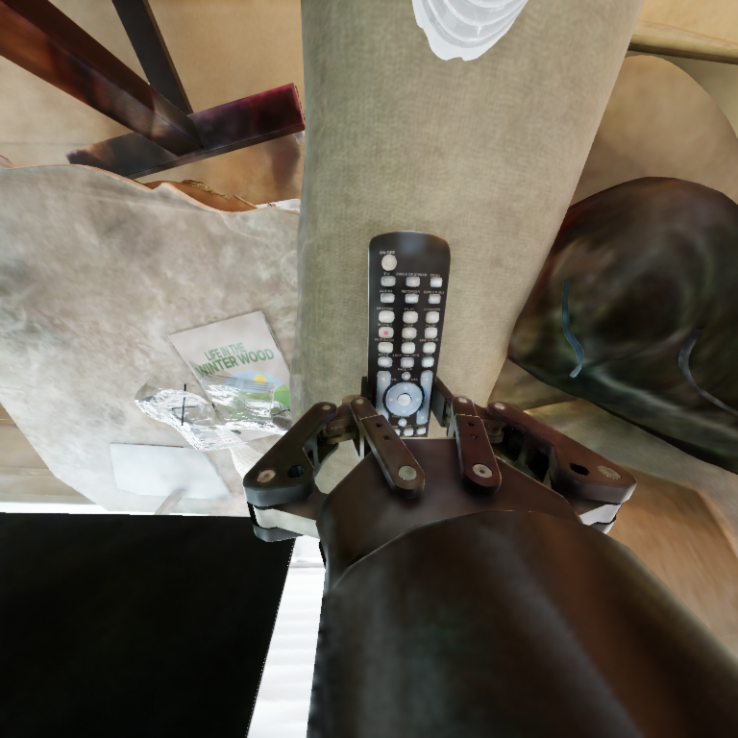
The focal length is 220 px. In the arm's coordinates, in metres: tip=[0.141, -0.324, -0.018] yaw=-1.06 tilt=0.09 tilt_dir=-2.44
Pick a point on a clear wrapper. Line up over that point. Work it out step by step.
Clear wrapper: at (243, 392)
Spot straight below the gripper: (390, 361)
Gap right in the image ≈ -0.204 m
Gap up in the image ≈ -0.088 m
Image right, in the arm's axes = (cos(yaw), sin(yaw)) = (cos(-1.06), sin(-1.06)) = (0.489, -0.872)
Image up, in the arm's axes = (-sin(yaw), cos(yaw)) = (0.872, 0.489)
Move = gap right × image right + gap up × image up = -0.204 × (0.489, -0.872) + (-0.088) × (0.872, 0.489) = (-0.176, 0.135) m
Goal = tip + move = (0.141, -0.324) + (-0.176, 0.135) = (-0.035, -0.189) m
Length of the move = √((-0.176)² + 0.135²) = 0.222 m
Lined up before the move (within 0.02 m)? 0.222 ≥ 0.02, so no
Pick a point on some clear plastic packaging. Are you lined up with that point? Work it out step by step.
Clear plastic packaging: at (201, 420)
Spot straight below the gripper: (390, 361)
Gap right in the image ≈ -0.288 m
Gap up in the image ≈ -0.144 m
Image right, in the arm's axes = (cos(yaw), sin(yaw)) = (cos(-1.06), sin(-1.06)) = (0.489, -0.872)
Image up, in the arm's axes = (-sin(yaw), cos(yaw)) = (0.872, 0.489)
Move = gap right × image right + gap up × image up = -0.288 × (0.489, -0.872) + (-0.144) × (0.872, 0.489) = (-0.266, 0.181) m
Goal = tip + move = (0.141, -0.324) + (-0.266, 0.181) = (-0.125, -0.143) m
Length of the move = √((-0.266)² + 0.181²) = 0.322 m
Lined up (within 0.02 m)? 0.322 ≥ 0.02, so no
